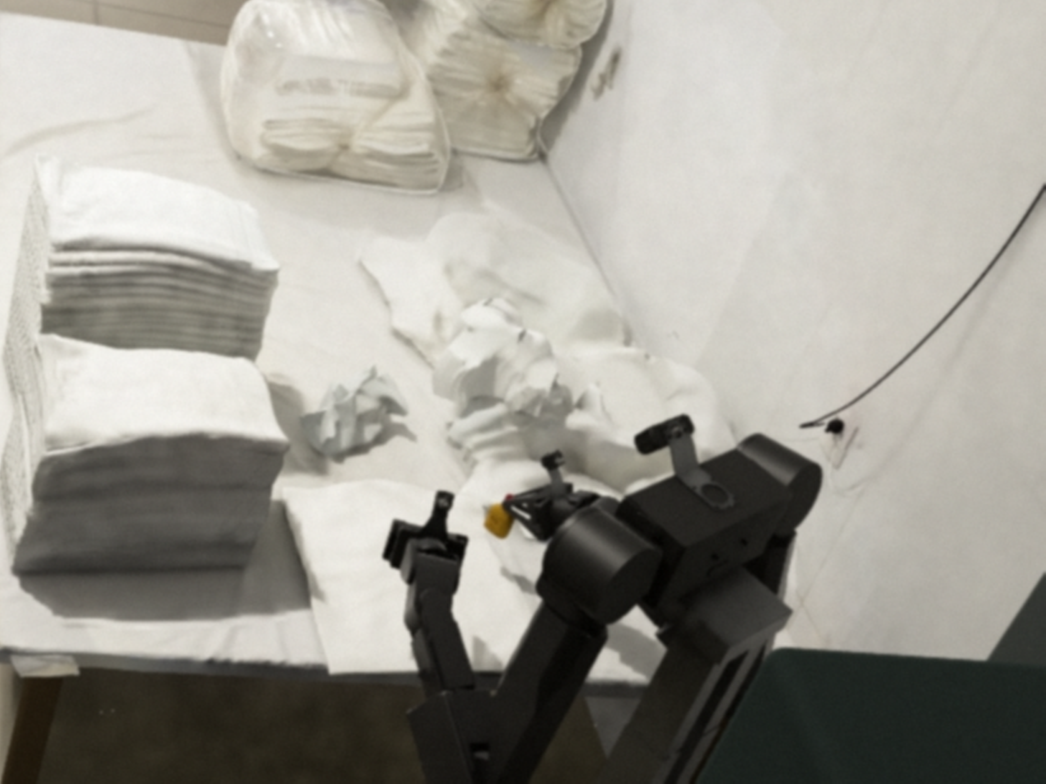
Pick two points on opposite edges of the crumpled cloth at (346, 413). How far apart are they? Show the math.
Actual span ~ 19.6 cm
Endpoints: (309, 442), (393, 379)
Apparent span = sqrt((393 - 309)**2 + (442 - 379)**2) = 105 px
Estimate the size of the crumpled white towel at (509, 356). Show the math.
Actual span ~ 20.5 cm
Endpoints: (448, 344), (558, 367)
Apparent span = sqrt((558 - 448)**2 + (367 - 344)**2) = 112 px
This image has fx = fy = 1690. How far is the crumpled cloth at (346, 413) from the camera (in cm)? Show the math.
Distance = focal length * actual span / apparent span = 1690 * 19.6 / 105 = 315.5 cm
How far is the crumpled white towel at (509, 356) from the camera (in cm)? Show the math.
Distance = focal length * actual span / apparent span = 1690 * 20.5 / 112 = 309.3 cm
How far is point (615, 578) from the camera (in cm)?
215.2
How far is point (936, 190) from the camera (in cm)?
271.3
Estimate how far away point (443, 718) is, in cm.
229.0
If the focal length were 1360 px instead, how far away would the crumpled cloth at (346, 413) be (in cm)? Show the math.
Distance = focal length * actual span / apparent span = 1360 * 19.6 / 105 = 253.9 cm
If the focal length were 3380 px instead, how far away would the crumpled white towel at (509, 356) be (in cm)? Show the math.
Distance = focal length * actual span / apparent span = 3380 * 20.5 / 112 = 618.7 cm
